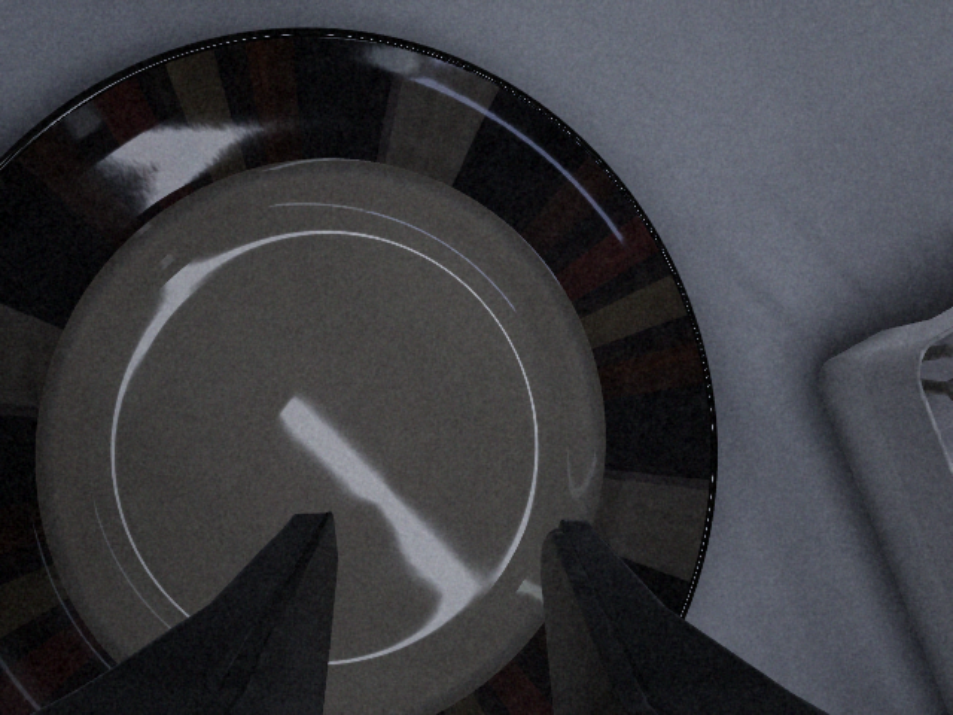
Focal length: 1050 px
fingertip approach distance the point at [504, 545]	3 in.
fingertips → the point at [487, 322]	7 in.
the point at [100, 8] separation from fingertips	8 in.
the point at [504, 545] L/R of the fingertips	Right.
